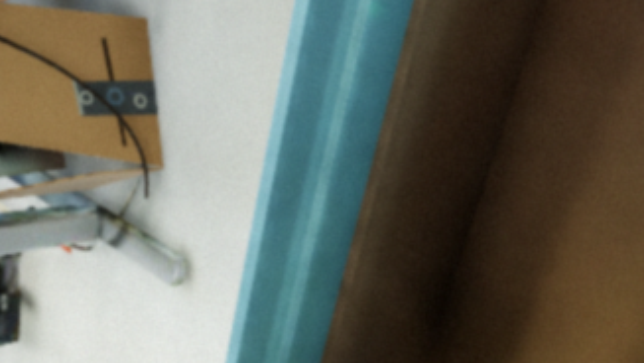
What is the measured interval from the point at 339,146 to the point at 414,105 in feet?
0.062

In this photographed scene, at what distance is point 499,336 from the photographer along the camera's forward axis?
0.542ft

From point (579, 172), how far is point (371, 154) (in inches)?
2.07

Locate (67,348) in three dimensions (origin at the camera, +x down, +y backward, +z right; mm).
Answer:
(444, -1760, -658)

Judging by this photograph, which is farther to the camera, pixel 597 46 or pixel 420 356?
pixel 420 356

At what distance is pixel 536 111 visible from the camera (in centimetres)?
15.3

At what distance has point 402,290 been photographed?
0.525 feet

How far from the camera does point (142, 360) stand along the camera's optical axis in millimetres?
1538

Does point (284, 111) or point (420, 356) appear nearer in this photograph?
point (284, 111)

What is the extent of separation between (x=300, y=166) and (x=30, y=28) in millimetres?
1210

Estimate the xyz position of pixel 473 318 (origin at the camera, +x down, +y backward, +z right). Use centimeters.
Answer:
(3.8, -17.0, 4.2)

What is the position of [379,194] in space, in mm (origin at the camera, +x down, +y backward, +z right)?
(3, -140, 13)

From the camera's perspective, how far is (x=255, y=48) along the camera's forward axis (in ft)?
3.878

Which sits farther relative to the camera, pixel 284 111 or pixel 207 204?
pixel 207 204

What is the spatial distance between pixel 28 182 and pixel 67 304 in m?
0.321

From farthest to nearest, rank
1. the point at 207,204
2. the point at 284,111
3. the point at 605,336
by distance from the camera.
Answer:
1. the point at 207,204
2. the point at 605,336
3. the point at 284,111

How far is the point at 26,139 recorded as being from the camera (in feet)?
3.936

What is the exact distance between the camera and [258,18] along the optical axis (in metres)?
1.168

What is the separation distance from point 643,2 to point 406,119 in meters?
0.059

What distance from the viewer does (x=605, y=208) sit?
14.3cm

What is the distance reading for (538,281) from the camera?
15.6 cm

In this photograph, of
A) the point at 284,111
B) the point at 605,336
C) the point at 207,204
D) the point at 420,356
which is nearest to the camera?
the point at 284,111

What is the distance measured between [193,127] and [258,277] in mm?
1211
